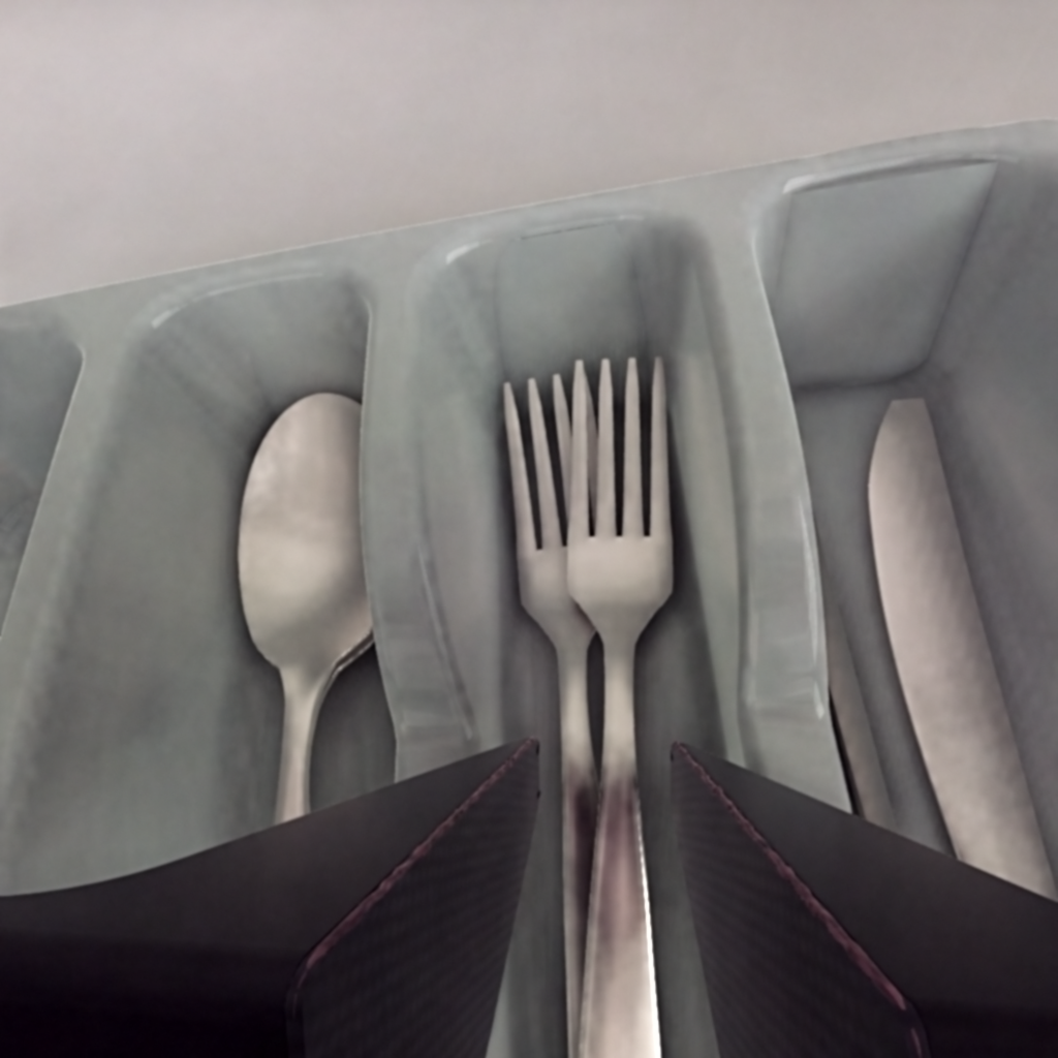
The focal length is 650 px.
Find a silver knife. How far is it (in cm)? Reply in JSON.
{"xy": [944, 627], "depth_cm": 13.3}
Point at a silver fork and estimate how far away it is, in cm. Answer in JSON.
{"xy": [619, 890], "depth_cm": 10.8}
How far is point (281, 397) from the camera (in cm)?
16.8
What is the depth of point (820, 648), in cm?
10.8
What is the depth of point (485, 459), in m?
0.158
